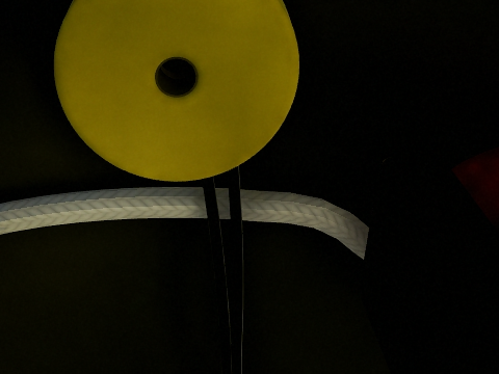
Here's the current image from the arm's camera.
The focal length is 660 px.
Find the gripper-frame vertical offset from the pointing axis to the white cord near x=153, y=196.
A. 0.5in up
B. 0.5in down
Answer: B
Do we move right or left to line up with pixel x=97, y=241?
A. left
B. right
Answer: A
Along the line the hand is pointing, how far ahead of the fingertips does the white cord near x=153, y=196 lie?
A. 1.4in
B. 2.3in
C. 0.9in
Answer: C
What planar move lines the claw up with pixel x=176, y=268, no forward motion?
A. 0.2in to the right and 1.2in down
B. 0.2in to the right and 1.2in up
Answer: A
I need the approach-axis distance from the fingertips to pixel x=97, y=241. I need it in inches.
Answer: 1.1in
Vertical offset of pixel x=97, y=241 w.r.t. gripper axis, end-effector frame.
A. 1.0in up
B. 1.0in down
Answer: B
